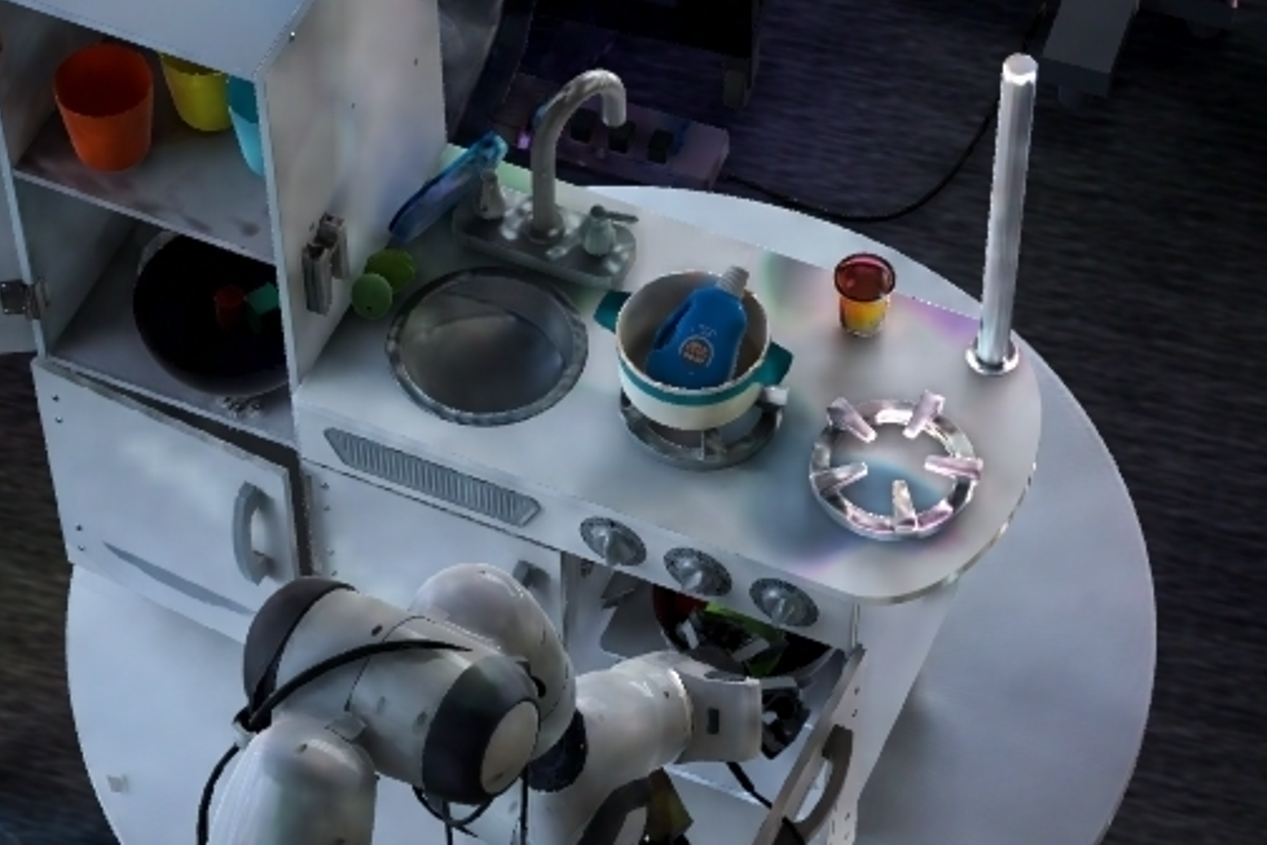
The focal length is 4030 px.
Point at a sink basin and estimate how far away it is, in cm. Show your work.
Pixel: (446, 353)
Edge pixels: (384, 347), (588, 347)
Size in pixels = 588 − 384 = 204 px
True size ≈ 16.8 cm
Depth = focal length × true size / size in pixels = 4030 × 16.8 / 204 = 331.9 cm
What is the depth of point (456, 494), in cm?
331.1
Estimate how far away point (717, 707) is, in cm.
313.1
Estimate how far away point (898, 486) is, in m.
3.208
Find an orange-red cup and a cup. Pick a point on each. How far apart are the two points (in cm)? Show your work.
Orange-red cup: at (99, 101), depth ≈ 325.3 cm
Cup: at (866, 298), depth ≈ 334.8 cm
Gap across the image ≈ 64.3 cm
Depth gap = 334.8 − 325.3 = 9.5 cm
Straight-line distance = √(gap across the image² + depth gap²) = √(64.3² + 9.5²) = 65.0 cm
